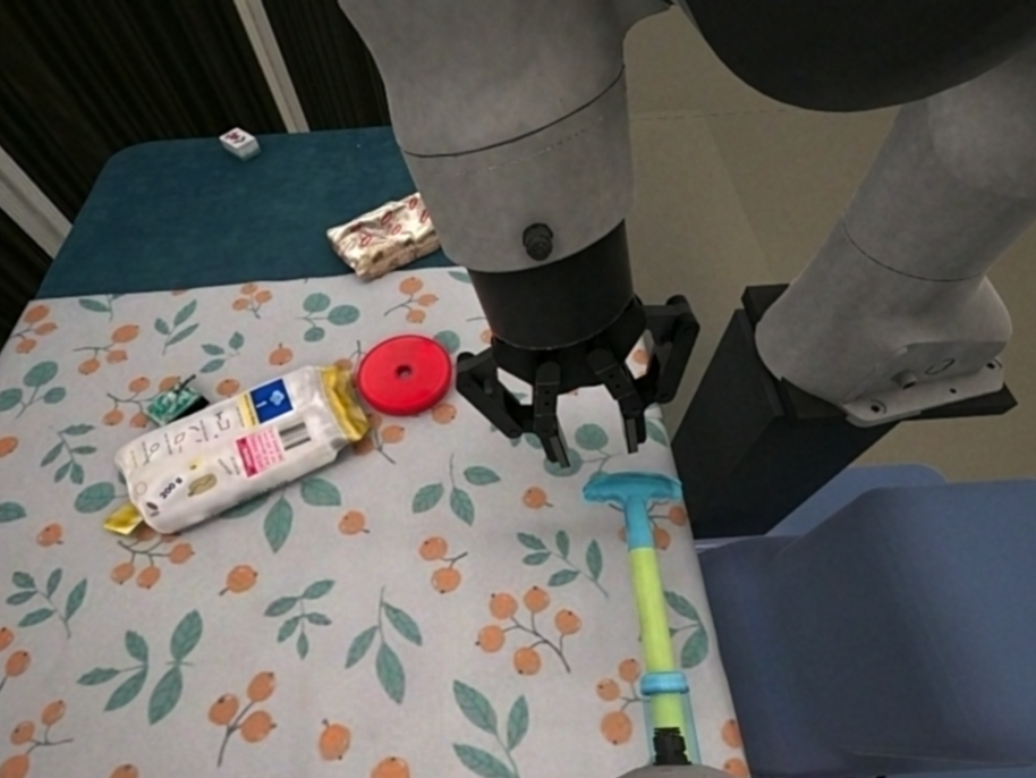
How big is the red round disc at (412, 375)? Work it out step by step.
Actual size ≈ 9.9 cm
Edge pixels: (357, 375), (453, 375)
Apparent size = 453 - 357 = 96 px
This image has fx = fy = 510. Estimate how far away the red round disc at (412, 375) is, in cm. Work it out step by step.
Distance = focal length * actual size / apparent size = 510 * 9.9 / 96 = 52.6 cm
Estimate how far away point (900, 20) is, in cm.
8.3
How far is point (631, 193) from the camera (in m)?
0.201
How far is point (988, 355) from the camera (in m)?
0.457
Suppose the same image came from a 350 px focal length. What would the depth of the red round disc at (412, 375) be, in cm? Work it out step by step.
Distance = focal length * actual size / apparent size = 350 * 9.9 / 96 = 36.1 cm
